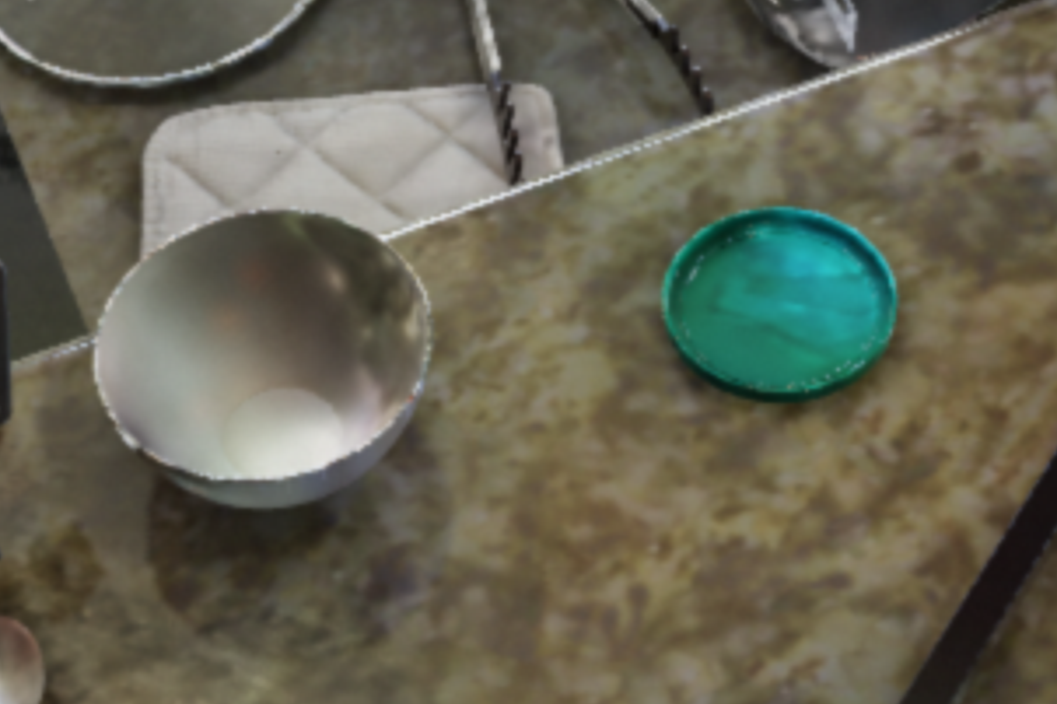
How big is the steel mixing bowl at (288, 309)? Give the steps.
True span: about 12.2 cm
Edges: (95, 359), (430, 359)
Span in pixels = 430 - 95 = 335 px
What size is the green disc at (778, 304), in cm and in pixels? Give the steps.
True span: about 8.9 cm
Edges: (662, 304), (895, 304)
Span in pixels = 895 - 662 = 233 px
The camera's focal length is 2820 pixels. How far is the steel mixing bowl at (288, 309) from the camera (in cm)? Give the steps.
Distance = focal length * true span / span in pixels = 2820 * 12.2 / 335 = 102.7 cm
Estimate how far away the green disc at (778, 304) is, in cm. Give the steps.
Distance = focal length * true span / span in pixels = 2820 * 8.9 / 233 = 107.7 cm
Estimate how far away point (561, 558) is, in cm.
102.3
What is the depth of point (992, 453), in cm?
103.4
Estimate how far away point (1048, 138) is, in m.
1.121
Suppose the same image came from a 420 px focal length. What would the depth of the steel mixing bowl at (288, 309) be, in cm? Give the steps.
Distance = focal length * true span / span in pixels = 420 * 12.2 / 335 = 15.3 cm
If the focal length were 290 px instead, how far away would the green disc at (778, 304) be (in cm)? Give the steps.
Distance = focal length * true span / span in pixels = 290 * 8.9 / 233 = 11.1 cm
